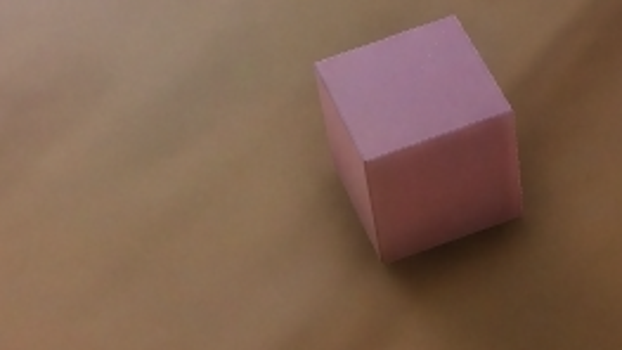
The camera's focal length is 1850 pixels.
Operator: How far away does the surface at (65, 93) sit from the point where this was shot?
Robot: approx. 0.411 metres
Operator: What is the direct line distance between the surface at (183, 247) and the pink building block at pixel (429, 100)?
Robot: approx. 0.061 metres
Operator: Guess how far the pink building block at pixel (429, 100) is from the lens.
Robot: approx. 0.351 metres
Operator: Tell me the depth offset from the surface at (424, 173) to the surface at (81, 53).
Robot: approx. 0.070 metres
